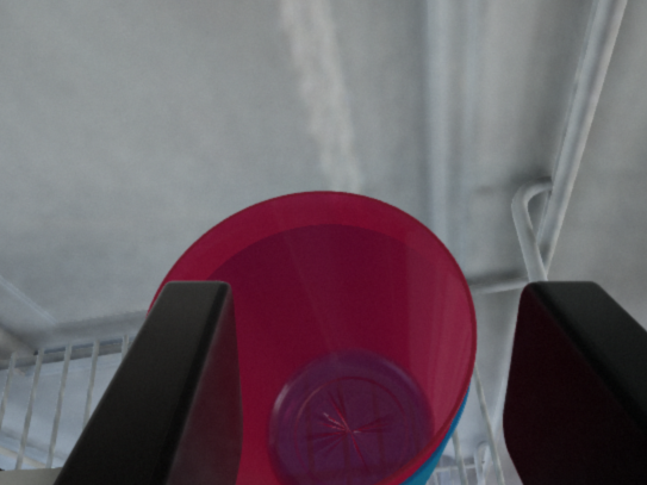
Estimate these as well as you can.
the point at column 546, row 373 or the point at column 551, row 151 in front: point at column 546, row 373
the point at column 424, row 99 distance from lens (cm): 17.7
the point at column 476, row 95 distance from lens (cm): 16.5
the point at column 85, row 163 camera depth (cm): 17.9
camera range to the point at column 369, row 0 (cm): 14.7
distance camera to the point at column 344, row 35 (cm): 15.5
